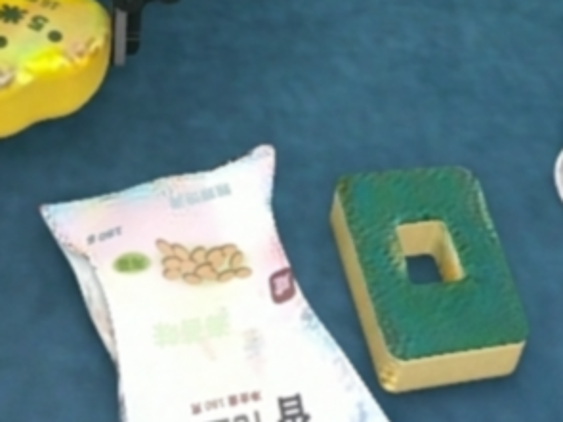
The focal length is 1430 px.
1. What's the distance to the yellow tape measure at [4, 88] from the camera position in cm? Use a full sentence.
From the lens, the yellow tape measure at [4, 88] is about 64.7 centimeters away.
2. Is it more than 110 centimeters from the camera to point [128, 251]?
No
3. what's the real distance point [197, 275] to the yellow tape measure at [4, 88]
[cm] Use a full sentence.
The yellow tape measure at [4, 88] lies at a distance from point [197, 275] of about 12.1 centimeters.
